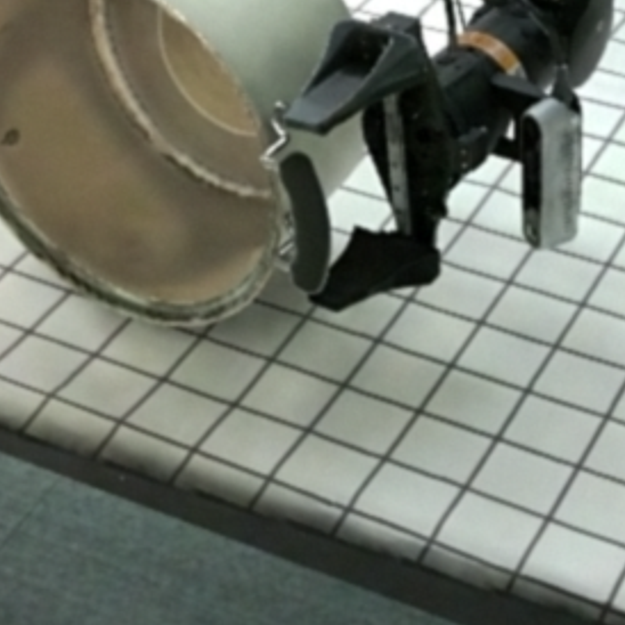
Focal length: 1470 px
please estimate depth for the spot at (491, 39)
=> 32.1 in.
Give me the depth of the silver pot at (163, 87).
=> 37.2 in.
Is the spot at (496, 233) or the spot at (534, 176) the nearer one?
=> The spot at (534, 176).
How far away from the viewer does the spot at (226, 210) sit?
=> 37.3 in.
